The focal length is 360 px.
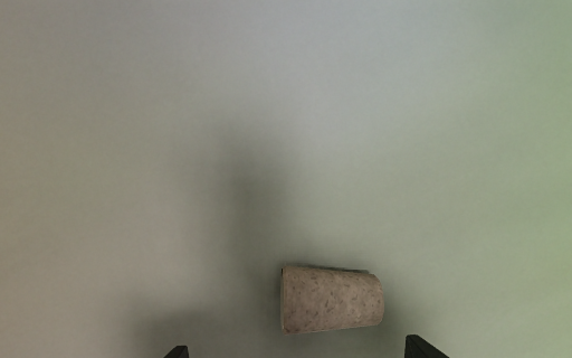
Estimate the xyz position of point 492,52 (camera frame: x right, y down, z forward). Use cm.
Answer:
(6.9, -4.2, 12.0)

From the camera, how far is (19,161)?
0.433ft

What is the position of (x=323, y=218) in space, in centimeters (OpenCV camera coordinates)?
(1.4, 1.4, 13.1)

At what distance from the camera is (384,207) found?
0.130 metres

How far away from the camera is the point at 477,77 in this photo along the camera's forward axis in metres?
0.122

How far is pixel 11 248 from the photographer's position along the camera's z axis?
0.137 m

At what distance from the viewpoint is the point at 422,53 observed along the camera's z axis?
12.1 cm

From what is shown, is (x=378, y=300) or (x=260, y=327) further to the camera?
(x=260, y=327)

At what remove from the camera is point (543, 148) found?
125 millimetres

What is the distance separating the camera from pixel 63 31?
0.124 meters

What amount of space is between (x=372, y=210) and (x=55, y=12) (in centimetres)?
12.9

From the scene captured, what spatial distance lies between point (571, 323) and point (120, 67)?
18.9 cm

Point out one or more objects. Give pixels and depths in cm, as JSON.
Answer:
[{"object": "cork stopper", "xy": [302, 300], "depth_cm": 11.5}]

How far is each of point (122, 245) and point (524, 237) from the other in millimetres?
148

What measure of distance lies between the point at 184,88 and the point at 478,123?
0.102m

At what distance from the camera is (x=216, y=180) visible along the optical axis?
0.131 metres

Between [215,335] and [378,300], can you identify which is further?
[215,335]
